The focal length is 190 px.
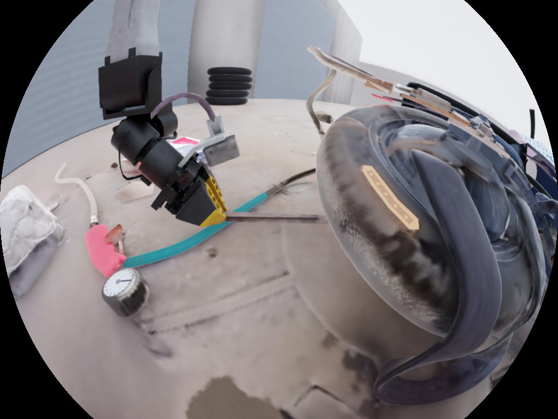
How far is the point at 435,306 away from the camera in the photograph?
86mm

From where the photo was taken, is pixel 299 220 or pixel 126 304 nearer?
pixel 126 304

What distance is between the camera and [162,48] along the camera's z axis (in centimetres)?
109.6

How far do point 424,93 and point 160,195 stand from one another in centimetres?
31.1

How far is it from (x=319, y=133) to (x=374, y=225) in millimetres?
179

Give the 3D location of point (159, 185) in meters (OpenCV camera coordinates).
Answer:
(-0.157, -0.032, 0.218)

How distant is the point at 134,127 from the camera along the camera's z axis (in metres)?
0.177

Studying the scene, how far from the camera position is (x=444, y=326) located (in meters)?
0.082

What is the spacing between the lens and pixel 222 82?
148.7 cm

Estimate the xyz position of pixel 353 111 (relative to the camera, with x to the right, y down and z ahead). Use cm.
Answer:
(10.4, -13.7, 23.0)

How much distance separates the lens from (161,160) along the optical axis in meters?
0.204

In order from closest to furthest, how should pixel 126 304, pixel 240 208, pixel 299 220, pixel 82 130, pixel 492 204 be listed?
1. pixel 492 204
2. pixel 126 304
3. pixel 299 220
4. pixel 240 208
5. pixel 82 130

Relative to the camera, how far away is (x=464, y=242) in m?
0.085

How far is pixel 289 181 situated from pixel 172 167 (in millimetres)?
273

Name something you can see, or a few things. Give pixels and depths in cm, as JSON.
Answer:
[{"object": "long metal bar", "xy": [253, 216], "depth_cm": 29.7}, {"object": "pink tyre inflator", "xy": [126, 282], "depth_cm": 16.2}, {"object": "beige air hose", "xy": [94, 207], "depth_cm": 27.9}, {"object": "teal hose", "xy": [156, 256], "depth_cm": 23.2}]

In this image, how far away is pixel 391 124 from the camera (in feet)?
0.766

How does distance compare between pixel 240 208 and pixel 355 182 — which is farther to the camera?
pixel 240 208

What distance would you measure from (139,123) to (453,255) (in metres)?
0.337
